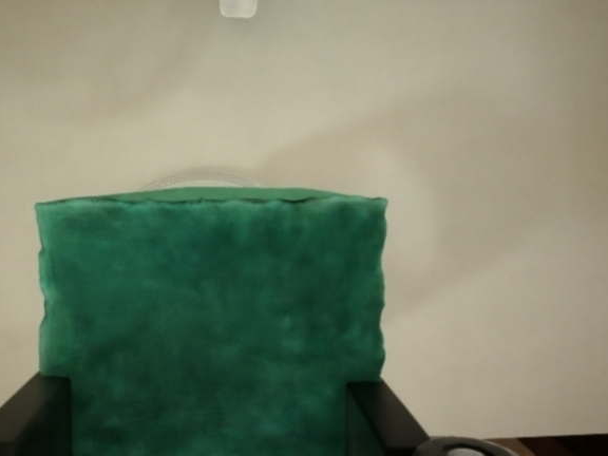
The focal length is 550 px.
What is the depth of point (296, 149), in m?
0.205
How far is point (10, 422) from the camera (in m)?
0.076
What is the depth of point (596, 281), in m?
0.210
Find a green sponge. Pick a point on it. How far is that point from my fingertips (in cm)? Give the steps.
Where the fingertips would meet: pixel (213, 414), depth ≈ 10.9 cm
Green sponge: pixel (236, 306), depth ≈ 9.4 cm
Forward = object depth - fingertip depth = 9.4 - 10.9 = -1.5 cm
Right of the fingertips ≈ 0.5 cm
Down from the fingertips ≈ -2.3 cm
Total distance = √(forward² + right² + down²) = √((-1.5)² + 0.5² + (-2.3)²) = 2.8 cm
